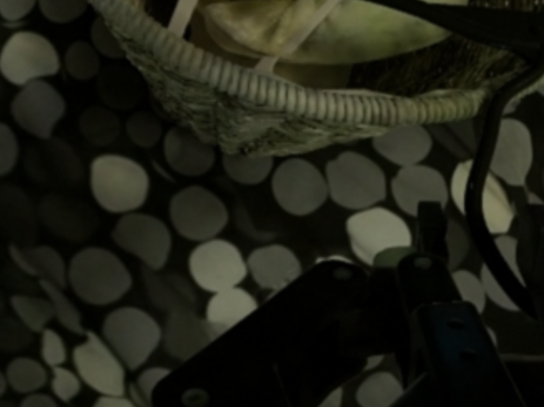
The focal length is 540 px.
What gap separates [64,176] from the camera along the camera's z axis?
372 mm

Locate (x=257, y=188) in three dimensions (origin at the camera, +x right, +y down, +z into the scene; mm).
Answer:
(-12, -12, 426)

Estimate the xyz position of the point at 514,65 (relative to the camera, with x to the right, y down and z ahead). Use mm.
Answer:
(109, -62, 218)

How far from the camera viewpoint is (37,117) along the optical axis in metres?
0.373

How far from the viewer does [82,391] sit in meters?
0.358

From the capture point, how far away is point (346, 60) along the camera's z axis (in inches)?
11.54

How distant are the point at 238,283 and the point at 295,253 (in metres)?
0.050

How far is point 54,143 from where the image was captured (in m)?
0.374

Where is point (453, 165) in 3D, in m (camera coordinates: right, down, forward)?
(0.161, -0.033, 0.457)

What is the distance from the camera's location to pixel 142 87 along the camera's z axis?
0.423m

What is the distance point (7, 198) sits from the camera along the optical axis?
0.360 m

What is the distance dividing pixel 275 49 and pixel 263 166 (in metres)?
0.164

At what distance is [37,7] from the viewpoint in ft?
1.212

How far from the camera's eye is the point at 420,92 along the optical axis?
0.300 m

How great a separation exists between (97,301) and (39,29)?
0.674ft
